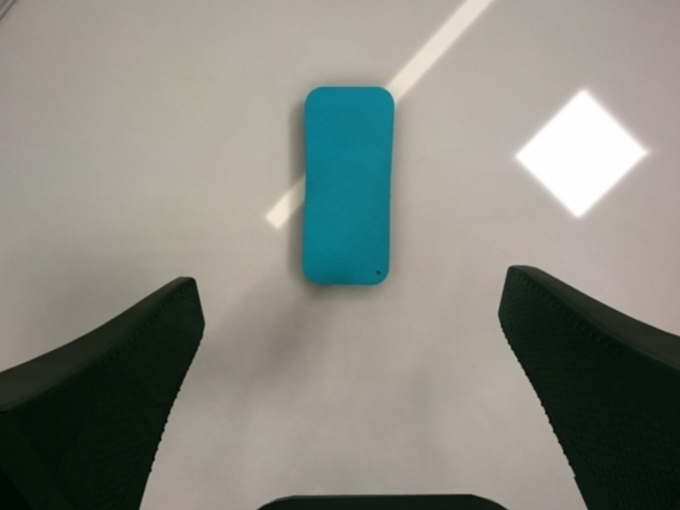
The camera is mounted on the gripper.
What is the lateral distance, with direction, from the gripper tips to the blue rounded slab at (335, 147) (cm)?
0.4 centimeters left
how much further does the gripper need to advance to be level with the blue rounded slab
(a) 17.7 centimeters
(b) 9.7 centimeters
b
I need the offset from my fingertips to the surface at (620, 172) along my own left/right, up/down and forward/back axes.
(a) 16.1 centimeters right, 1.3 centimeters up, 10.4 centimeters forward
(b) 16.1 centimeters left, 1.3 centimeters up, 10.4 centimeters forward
a
